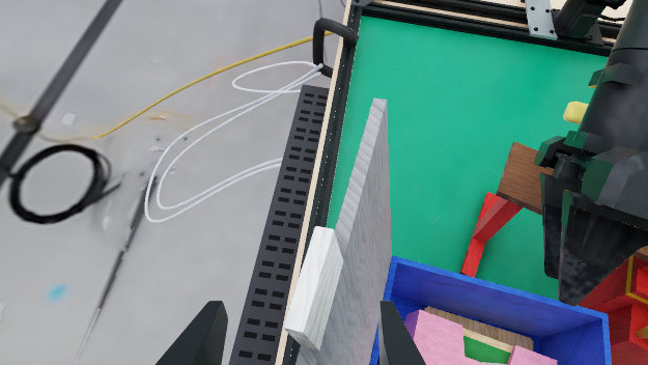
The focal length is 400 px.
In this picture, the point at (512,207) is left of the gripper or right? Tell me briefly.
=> Right!
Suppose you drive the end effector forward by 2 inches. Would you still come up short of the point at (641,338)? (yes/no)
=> yes
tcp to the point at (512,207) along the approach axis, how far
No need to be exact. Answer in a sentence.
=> I'd say 9 inches.
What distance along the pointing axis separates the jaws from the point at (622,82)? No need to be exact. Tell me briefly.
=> Approx. 6 inches.
